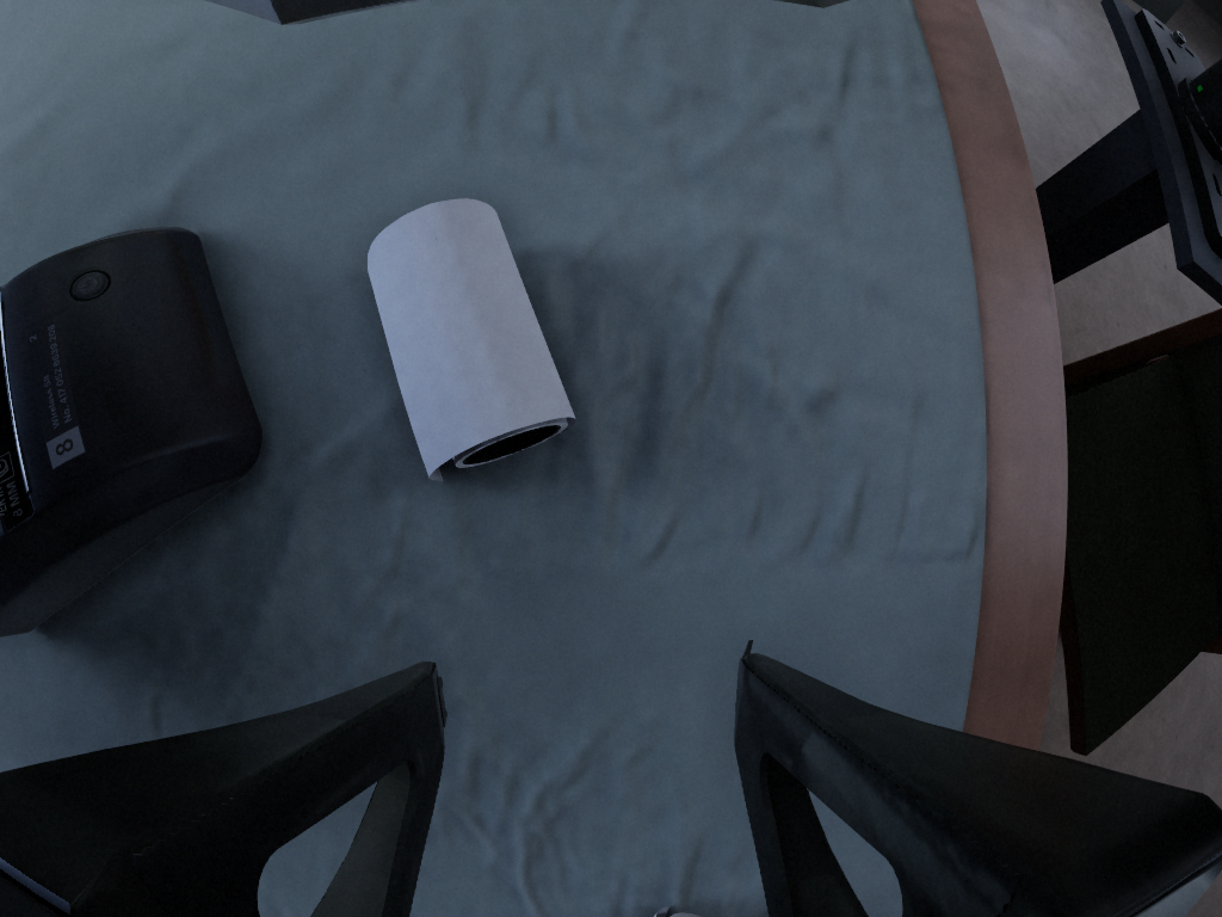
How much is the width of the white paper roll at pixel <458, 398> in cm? 3.4
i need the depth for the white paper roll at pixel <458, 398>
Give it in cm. 11.7
